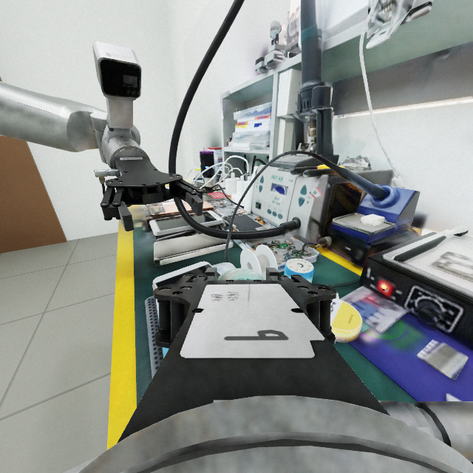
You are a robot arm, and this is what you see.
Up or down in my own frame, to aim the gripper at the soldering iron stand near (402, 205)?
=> Up.
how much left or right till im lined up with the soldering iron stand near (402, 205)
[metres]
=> Right 0.267 metres.
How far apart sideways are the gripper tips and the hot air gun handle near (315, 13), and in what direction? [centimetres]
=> Right 12.3 centimetres.
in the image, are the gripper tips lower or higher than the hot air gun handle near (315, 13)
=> Lower.
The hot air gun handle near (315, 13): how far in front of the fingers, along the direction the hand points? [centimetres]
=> Approximately 17.5 centimetres.
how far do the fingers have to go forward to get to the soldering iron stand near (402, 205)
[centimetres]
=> Approximately 16.3 centimetres.
